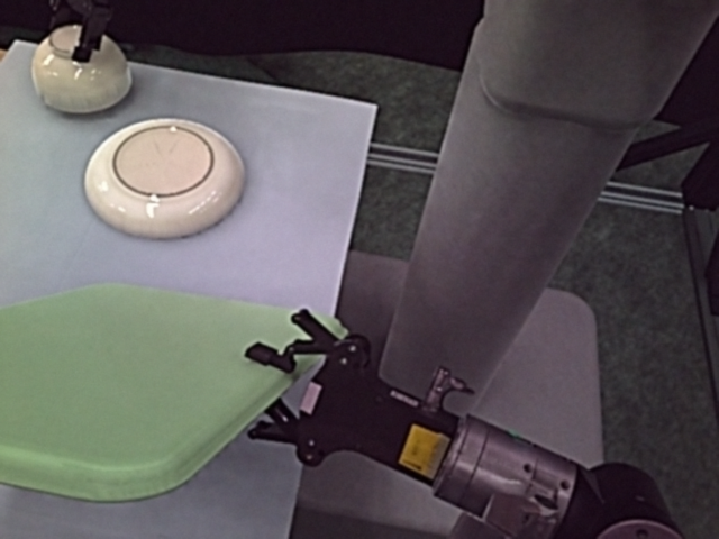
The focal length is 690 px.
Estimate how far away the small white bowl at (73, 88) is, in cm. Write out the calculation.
Real size ≈ 10.8 cm
Edges: (33, 80), (124, 57)
Size in pixels = √((124 − 33)² + (80 − 57)²) = 94 px
Distance = focal length × real size ÷ size in pixels = 690 × 10.8 ÷ 94 = 79.3 cm
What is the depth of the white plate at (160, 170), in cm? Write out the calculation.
Real size ≈ 17.5 cm
Edges: (85, 178), (244, 178)
Size in pixels = 244 − 85 = 159 px
Distance = focal length × real size ÷ size in pixels = 690 × 17.5 ÷ 159 = 75.9 cm
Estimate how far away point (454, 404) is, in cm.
100.9
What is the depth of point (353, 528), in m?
1.03
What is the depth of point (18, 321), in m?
0.50
